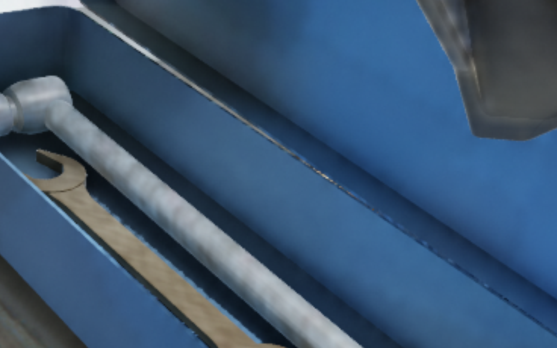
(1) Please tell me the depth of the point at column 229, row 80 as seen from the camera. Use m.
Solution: 0.348
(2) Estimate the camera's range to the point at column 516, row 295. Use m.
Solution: 0.252
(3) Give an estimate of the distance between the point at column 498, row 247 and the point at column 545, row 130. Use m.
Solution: 0.114
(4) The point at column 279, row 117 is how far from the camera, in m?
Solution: 0.328
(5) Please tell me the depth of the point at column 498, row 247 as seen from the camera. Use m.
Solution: 0.269
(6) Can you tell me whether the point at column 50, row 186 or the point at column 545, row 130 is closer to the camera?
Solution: point at column 545, row 130
